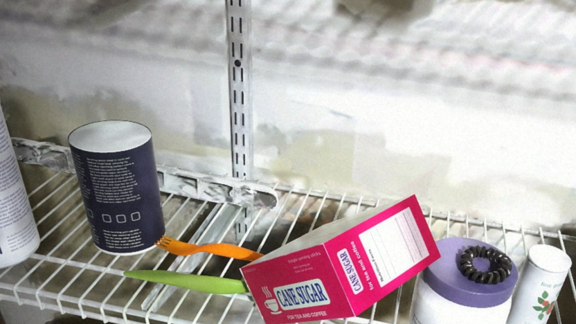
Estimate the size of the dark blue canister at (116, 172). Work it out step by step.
Physical size ≈ 15.4 cm
Edge pixels: (106, 120), (133, 254)
Size in pixels = √((133 − 106)² + (254 − 120)²) = 137 px
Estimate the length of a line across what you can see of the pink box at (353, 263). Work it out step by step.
Physical size ≈ 18.8 cm
Edge pixels: (256, 307), (430, 230)
Size in pixels = √((430 − 256)² + (307 − 230)²) = 190 px
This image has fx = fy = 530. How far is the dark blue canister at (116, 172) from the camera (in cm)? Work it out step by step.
Distance from the camera = focal length × physical size / size in pixels = 530 × 15.4 / 137 = 59.6 cm
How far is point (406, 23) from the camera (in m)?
0.638
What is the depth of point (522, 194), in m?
0.736
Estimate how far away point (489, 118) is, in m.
0.684
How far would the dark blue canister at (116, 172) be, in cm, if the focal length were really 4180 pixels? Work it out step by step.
Distance from the camera = focal length × physical size / size in pixels = 4180 × 15.4 / 137 = 469.9 cm
